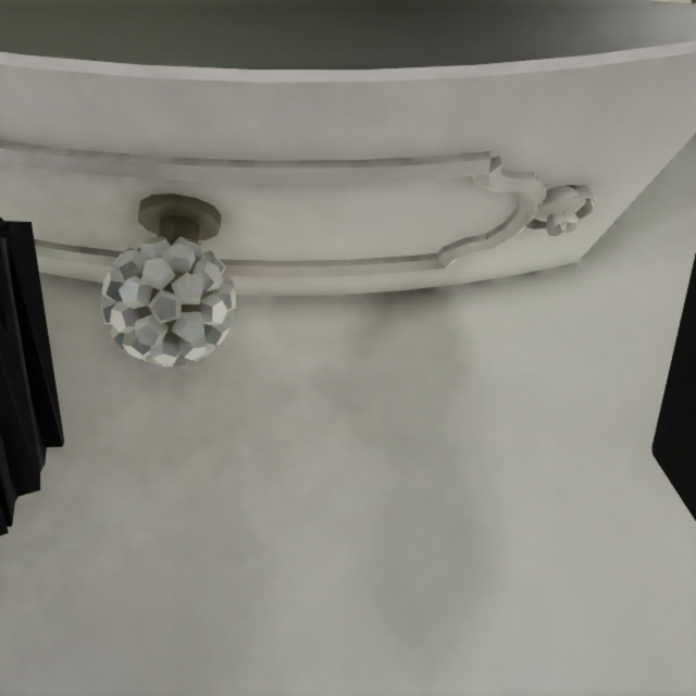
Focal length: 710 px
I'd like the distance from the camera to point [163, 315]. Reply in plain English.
From the lens, point [163, 315] is about 10.7 cm away.
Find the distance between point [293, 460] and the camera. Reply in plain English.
In this image, the depth of point [293, 460] is roughly 15.2 cm.
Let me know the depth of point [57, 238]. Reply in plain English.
Looking through the camera, point [57, 238] is about 13.7 cm away.
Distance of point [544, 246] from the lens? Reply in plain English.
The estimated depth of point [544, 246] from the camera is 14.9 cm.
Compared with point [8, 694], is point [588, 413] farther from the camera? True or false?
True.
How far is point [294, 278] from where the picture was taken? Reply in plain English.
The estimated depth of point [294, 278] from the camera is 15.0 cm.
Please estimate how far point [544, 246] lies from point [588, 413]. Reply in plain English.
The estimated distance from point [588, 413] to point [544, 246] is 3.9 cm.
